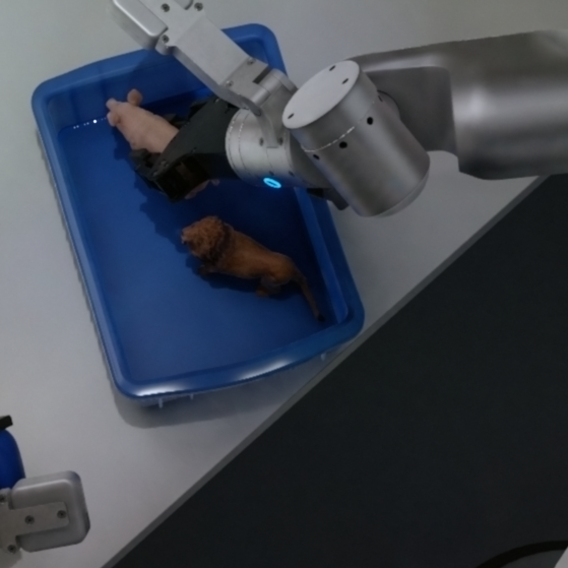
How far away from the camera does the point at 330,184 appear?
5.446 ft

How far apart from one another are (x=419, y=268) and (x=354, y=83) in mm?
334

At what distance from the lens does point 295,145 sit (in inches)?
64.87

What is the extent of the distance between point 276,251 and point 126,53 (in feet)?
0.585

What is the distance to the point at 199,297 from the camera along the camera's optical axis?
189.2cm

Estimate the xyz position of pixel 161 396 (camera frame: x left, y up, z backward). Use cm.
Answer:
(8.4, -7.7, -180.2)

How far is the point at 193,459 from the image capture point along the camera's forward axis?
185.9cm

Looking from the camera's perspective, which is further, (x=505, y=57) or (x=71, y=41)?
(x=71, y=41)

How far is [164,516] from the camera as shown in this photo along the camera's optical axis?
1.860 metres

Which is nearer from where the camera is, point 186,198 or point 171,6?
point 171,6

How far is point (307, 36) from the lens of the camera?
195.8cm

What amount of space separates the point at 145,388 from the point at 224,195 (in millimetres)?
185

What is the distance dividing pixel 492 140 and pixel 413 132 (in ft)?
0.273

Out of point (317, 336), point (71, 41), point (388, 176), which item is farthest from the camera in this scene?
point (71, 41)

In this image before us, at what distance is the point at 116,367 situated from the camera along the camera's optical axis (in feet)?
5.919

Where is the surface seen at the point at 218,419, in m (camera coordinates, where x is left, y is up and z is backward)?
(0.046, -0.096, -1.868)

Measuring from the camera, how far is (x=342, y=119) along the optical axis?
5.219 ft
